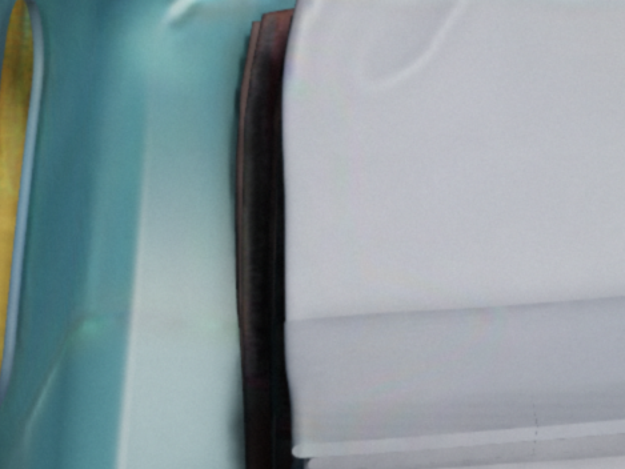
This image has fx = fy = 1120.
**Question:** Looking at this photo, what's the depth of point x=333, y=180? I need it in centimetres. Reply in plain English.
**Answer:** The camera is 23.4cm from point x=333, y=180.

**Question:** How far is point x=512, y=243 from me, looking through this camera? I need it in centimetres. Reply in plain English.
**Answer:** Roughly 23.6cm.

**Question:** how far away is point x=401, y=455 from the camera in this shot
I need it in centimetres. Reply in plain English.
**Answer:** The depth is 21.2cm.

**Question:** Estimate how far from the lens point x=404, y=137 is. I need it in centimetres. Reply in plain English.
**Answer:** 23.5cm or so.

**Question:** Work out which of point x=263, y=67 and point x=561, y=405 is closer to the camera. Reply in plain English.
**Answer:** Point x=561, y=405 is nearer the lens.

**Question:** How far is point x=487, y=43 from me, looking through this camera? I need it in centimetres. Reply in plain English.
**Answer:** Maybe 24.0cm.

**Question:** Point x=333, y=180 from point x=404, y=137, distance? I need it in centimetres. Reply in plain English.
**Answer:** Roughly 1.8cm in a straight line.

